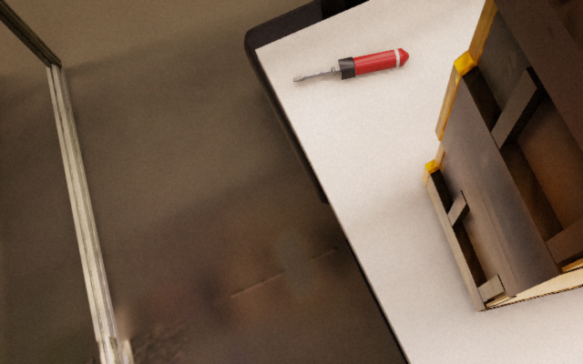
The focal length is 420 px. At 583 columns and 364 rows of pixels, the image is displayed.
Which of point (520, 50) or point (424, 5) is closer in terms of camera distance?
point (520, 50)

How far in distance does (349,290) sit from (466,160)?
78.6cm

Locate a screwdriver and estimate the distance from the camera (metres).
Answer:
[344,67], 0.528 metres

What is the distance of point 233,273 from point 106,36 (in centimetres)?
108.7

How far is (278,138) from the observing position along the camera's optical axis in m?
1.267

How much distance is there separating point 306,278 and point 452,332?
688 millimetres

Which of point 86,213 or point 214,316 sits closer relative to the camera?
point 214,316

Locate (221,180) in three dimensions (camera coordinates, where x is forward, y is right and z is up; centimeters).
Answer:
(123.7, -20.4, 0.4)

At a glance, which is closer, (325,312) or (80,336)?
(325,312)

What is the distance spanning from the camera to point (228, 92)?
54.36 inches

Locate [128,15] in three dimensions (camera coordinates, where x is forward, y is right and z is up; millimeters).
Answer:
(1639, -630, 648)

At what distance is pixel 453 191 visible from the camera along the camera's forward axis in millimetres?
380

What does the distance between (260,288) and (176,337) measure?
9.48 inches

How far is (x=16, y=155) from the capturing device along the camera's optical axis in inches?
55.91

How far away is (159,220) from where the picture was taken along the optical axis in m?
1.214

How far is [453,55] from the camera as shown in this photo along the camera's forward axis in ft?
1.757

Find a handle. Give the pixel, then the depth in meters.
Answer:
[395,58], 0.525 meters

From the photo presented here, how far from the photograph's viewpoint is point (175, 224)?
1200mm

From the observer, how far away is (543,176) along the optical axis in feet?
0.726
